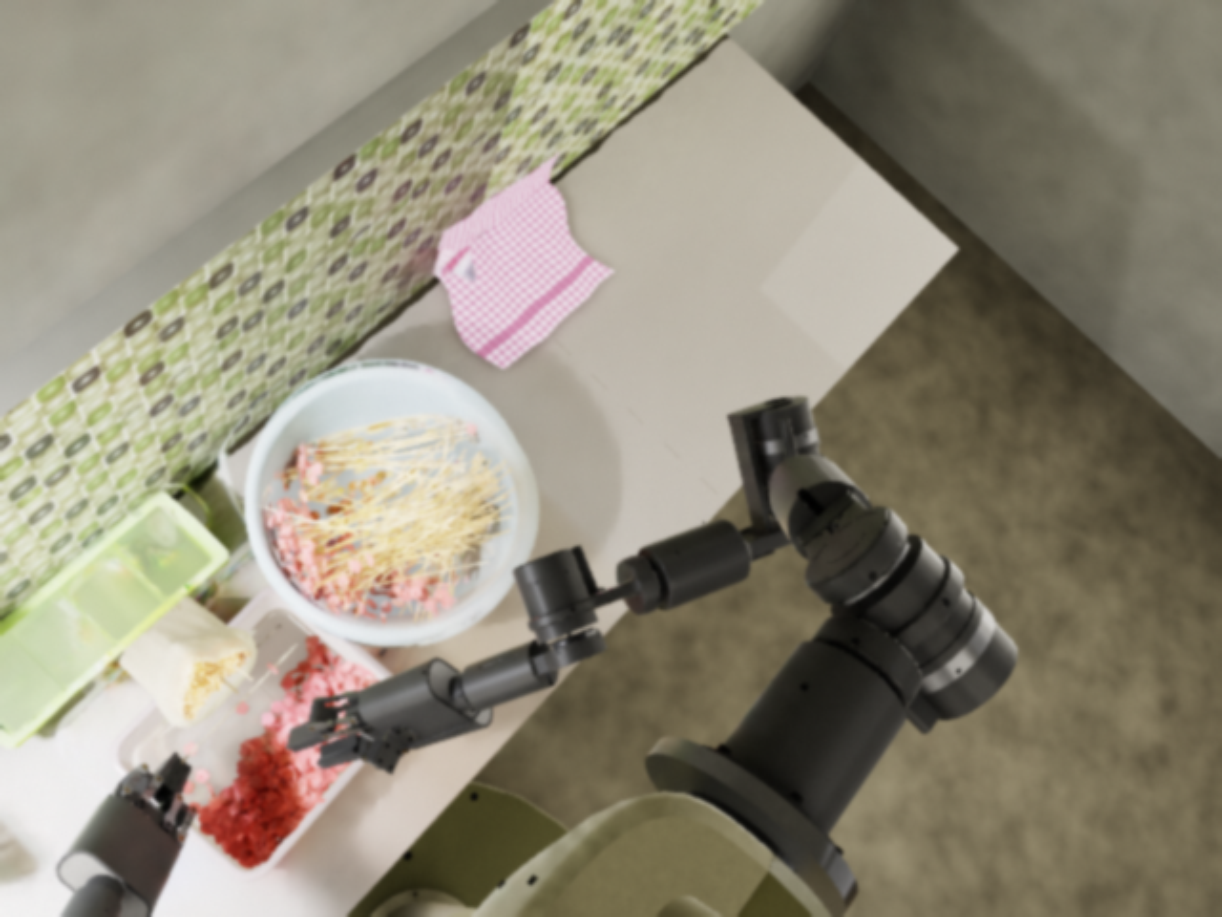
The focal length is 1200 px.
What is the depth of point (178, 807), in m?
1.25
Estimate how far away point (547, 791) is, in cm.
224.2
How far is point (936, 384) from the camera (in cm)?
274.2
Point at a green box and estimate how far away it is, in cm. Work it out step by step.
Position in the image: (174, 560)
Opposite edges: (52, 577), (120, 654)
Size in pixels = sqrt((120 - 52)^2 + (654 - 577)^2) = 103 px
True size: about 11.7 cm
Distance from the camera = focal length * true size / size in pixels = 1200 * 11.7 / 103 = 136.3 cm
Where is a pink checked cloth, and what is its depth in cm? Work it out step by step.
Position in the image: (531, 247)
Opposite edges: (481, 205), (562, 318)
Size in pixels = sqrt((562 - 481)^2 + (318 - 205)^2) = 139 px
True size: about 19.6 cm
Distance from the camera = focal length * true size / size in pixels = 1200 * 19.6 / 139 = 169.2 cm
